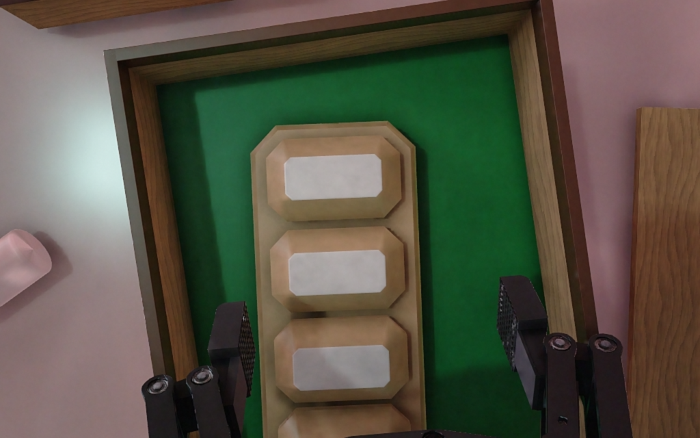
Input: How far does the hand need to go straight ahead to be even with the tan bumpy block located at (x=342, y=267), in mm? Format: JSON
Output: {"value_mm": 27}
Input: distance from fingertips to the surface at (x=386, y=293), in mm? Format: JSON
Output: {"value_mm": 28}
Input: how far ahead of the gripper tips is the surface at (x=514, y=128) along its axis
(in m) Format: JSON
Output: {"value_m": 0.074}
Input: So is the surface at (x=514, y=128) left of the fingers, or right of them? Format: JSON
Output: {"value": "right"}
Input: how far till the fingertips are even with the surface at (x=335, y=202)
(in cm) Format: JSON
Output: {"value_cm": 3.9}
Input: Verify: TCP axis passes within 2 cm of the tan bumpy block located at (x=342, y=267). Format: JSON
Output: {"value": true}
